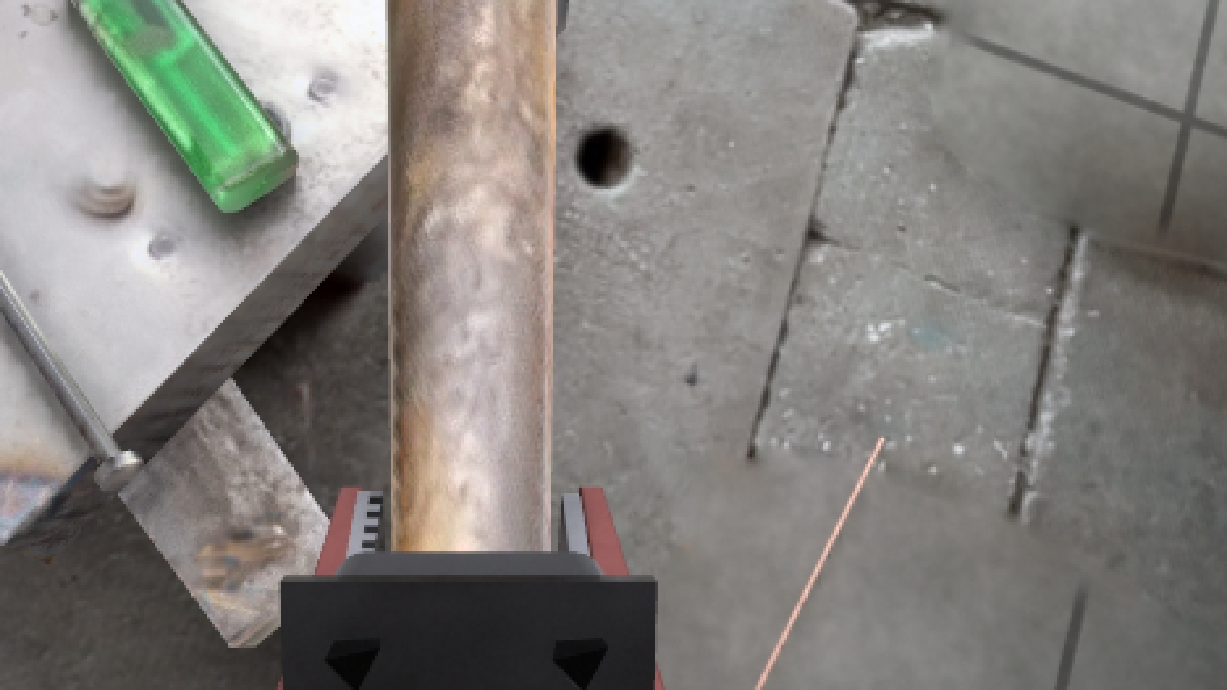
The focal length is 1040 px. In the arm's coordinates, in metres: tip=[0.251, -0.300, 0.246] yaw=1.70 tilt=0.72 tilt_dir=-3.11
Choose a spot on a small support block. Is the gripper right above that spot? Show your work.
Small support block: pixel (260, 526)
Going straight down, the gripper lands at: (432, 585)
Gap right in the picture ≈ -0.047 m
Gap up in the picture ≈ 0.012 m
Picture right, in the arm's axes = (cos(yaw), sin(yaw)) = (cos(1.70), sin(1.70)) = (-0.129, 0.992)
Picture up, in the arm's axes = (-sin(yaw), cos(yaw)) = (-0.992, -0.129)
Move = gap right × picture right + gap up × picture up = -0.047 × (-0.129, 0.992) + 0.012 × (-0.992, -0.129) = (-0.006, -0.048) m
Target = tip + move = (0.251, -0.300) + (-0.006, -0.048) = (0.245, -0.348) m
Distance to move = √((-0.006)² + (-0.048)²) = 0.048 m
Lined up (within 0.02 m)? 0.048 ≥ 0.02, so no
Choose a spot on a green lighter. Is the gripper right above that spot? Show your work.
Green lighter: pixel (158, 61)
Going straight down, the gripper lands at: (432, 585)
Gap right in the picture ≈ -0.071 m
Gap up in the picture ≈ 0.121 m
Picture right, in the arm's axes = (cos(yaw), sin(yaw)) = (cos(1.70), sin(1.70)) = (-0.129, 0.992)
Picture up, in the arm's axes = (-sin(yaw), cos(yaw)) = (-0.992, -0.129)
Move = gap right × picture right + gap up × picture up = -0.071 × (-0.129, 0.992) + 0.121 × (-0.992, -0.129) = (-0.111, -0.086) m
Target = tip + move = (0.251, -0.300) + (-0.111, -0.086) = (0.140, -0.386) m
Distance to move = √((-0.111)² + (-0.086)²) = 0.140 m
Lined up (within 0.02 m)? 0.140 ≥ 0.02, so no
